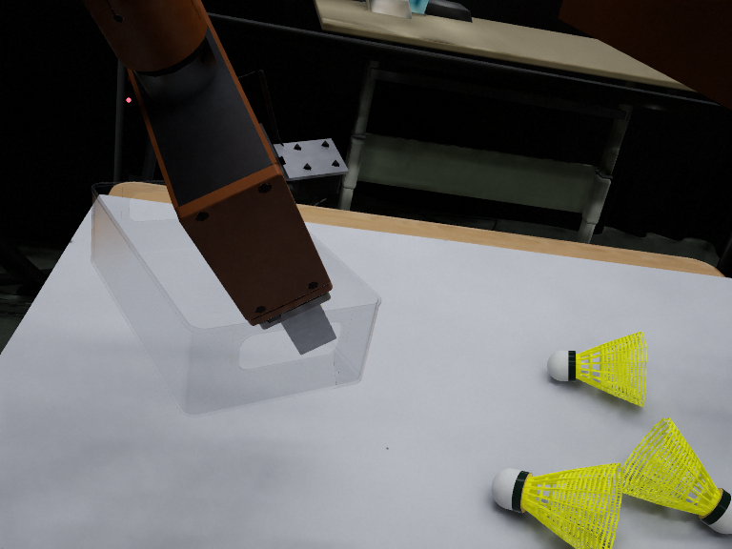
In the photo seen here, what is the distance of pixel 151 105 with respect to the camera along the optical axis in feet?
1.08

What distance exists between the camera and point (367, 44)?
145.2 cm

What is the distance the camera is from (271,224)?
1.027 feet

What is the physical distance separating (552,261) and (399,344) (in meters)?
0.31

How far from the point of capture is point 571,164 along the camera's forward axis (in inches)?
89.71

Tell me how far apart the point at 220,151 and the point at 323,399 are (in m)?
0.31

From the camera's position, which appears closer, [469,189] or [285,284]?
[285,284]

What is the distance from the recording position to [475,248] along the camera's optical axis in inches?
35.27

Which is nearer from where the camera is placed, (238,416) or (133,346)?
(238,416)

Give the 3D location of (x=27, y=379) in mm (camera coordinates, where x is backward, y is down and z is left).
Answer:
(-537, 74, 238)

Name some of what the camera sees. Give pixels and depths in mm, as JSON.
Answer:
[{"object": "yellow shuttlecock", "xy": [516, 486], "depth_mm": 497}]

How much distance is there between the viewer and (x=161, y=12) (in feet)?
0.95

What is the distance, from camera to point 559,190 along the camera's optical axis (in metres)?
2.31

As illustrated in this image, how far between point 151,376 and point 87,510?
0.449ft

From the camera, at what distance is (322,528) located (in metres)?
0.47

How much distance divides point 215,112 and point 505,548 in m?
0.33

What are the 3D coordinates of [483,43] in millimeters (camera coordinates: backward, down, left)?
(-1878, -569, -290)

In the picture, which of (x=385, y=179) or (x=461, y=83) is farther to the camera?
(x=385, y=179)
